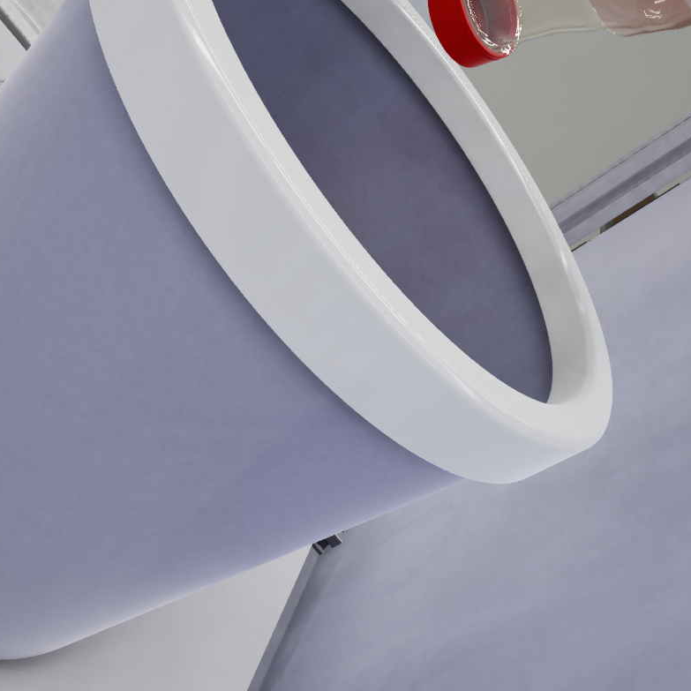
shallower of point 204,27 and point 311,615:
point 204,27
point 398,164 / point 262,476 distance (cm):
22.3
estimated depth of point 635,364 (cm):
62.1
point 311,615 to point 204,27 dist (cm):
47.9
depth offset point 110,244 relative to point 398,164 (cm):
-20.1
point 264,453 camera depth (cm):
28.5
